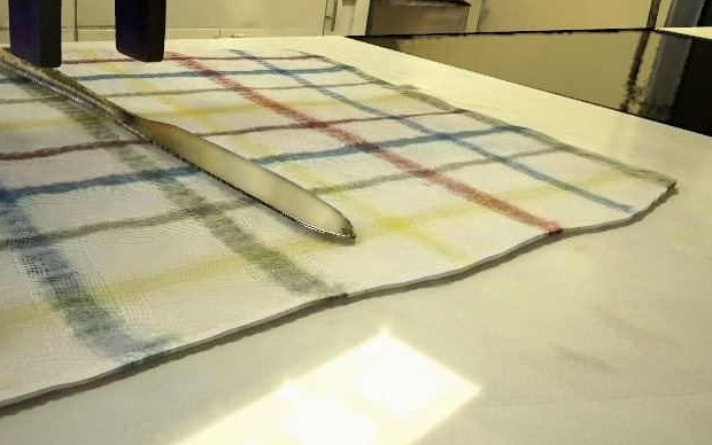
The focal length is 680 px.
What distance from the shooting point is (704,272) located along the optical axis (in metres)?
0.20

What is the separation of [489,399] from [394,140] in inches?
6.20

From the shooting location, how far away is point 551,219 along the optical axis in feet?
0.70

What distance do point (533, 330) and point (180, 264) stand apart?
82 millimetres

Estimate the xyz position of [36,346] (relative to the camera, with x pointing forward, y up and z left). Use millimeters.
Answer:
(119, -22, 57)

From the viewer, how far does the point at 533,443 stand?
119 millimetres

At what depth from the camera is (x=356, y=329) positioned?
144 mm

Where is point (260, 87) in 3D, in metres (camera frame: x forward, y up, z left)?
(0.322, 0.064, 0.046)

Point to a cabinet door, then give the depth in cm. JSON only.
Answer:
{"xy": [333, 26], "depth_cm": 211.1}

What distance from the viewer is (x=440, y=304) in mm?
159

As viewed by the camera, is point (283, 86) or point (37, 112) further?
point (283, 86)

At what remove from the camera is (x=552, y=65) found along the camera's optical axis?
554 millimetres

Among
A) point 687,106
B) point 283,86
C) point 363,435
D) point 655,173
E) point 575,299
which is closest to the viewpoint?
point 363,435

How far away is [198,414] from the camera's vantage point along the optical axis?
0.11 meters

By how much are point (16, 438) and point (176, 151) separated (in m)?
0.12

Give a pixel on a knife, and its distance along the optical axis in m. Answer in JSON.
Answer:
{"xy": [227, 161], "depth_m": 0.214}

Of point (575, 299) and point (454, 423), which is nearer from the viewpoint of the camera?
point (454, 423)

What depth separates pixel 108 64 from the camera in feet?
1.05

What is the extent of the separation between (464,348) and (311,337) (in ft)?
0.11
